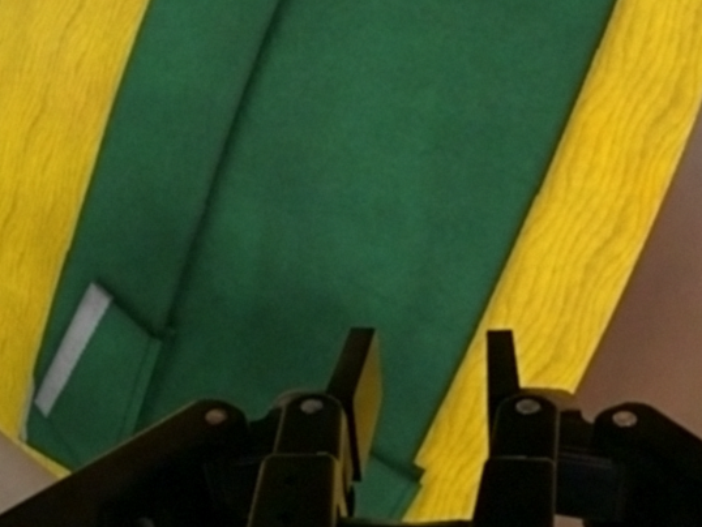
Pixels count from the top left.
If I'm looking through this camera, how far away is the spot at (693, 211)?
Answer: 31.0 cm
How far do you reckon the spot at (133, 480) is from the spot at (620, 16)?
Answer: 25.9 cm
Tell me how far into the scene the spot at (542, 148) sits, measured from the camera.
Answer: 25.8 cm
